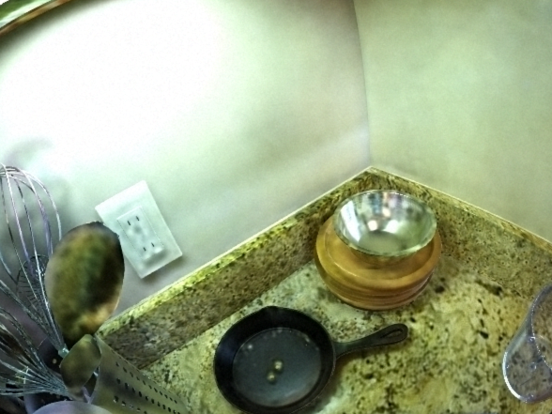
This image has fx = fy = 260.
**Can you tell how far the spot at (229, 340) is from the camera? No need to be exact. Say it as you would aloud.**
Thirty-three centimetres.

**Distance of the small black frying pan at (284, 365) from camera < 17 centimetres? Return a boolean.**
False

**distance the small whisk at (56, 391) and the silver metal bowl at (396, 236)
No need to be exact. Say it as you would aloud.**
Forty-five centimetres.

